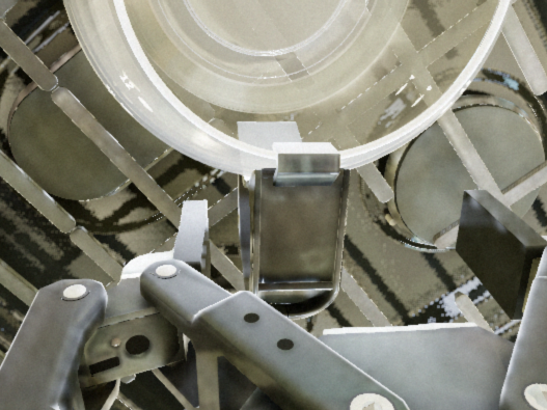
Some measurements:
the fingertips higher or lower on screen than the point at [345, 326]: Higher.
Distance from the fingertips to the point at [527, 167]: 233 mm.
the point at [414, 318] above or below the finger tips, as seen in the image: Below.
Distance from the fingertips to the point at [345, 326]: 272 mm.
